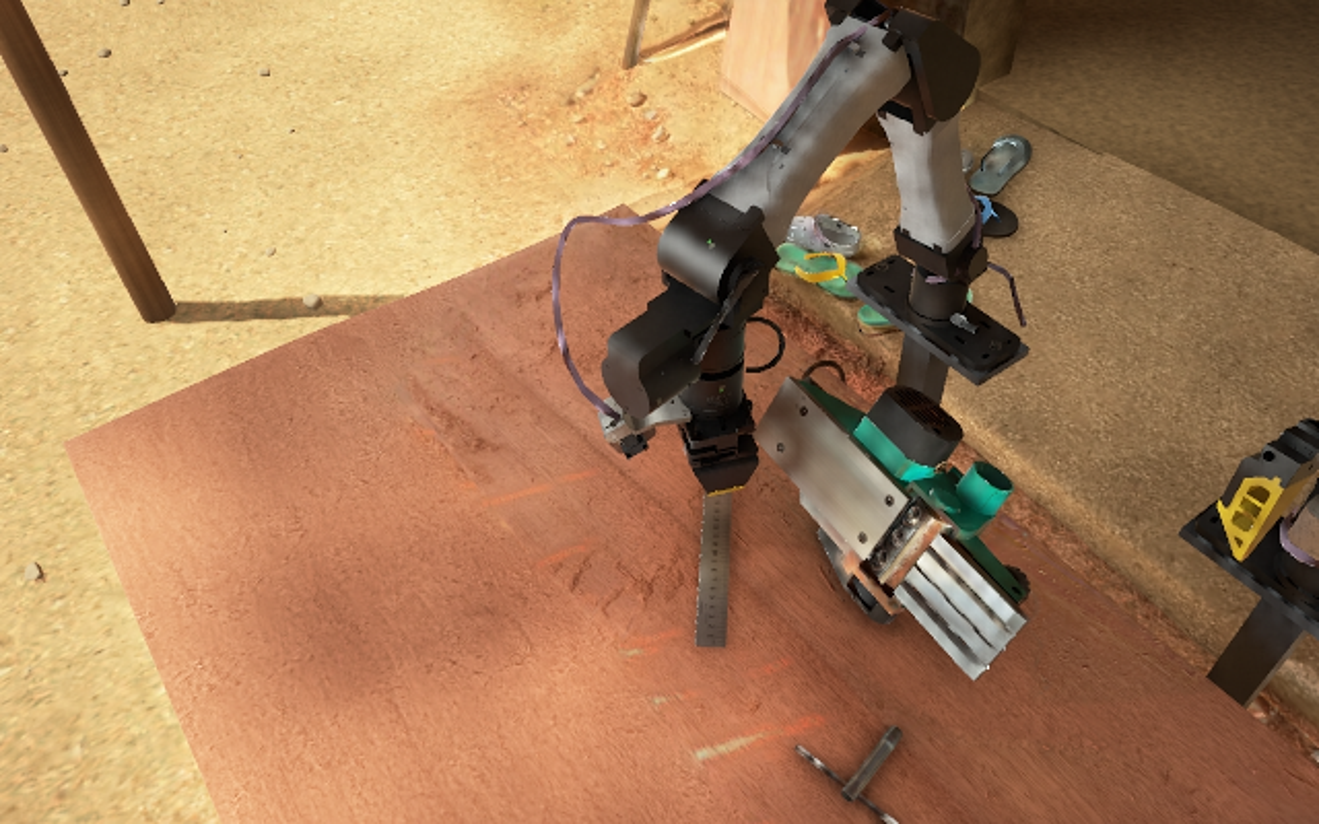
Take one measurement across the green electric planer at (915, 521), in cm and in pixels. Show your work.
Real size ~ 30.2 cm
Edges: (785, 381), (1019, 634)
Apparent size = sqrt((1019 - 785)**2 + (634 - 381)**2) = 345 px
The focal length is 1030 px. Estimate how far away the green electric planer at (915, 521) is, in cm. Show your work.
Distance = focal length * real size / apparent size = 1030 * 30.2 / 345 = 90.2 cm
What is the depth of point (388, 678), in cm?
88.2
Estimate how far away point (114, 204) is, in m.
2.128
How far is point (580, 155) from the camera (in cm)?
270.5
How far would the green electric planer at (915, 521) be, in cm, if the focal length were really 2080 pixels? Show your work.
Distance = focal length * real size / apparent size = 2080 * 30.2 / 345 = 182.1 cm
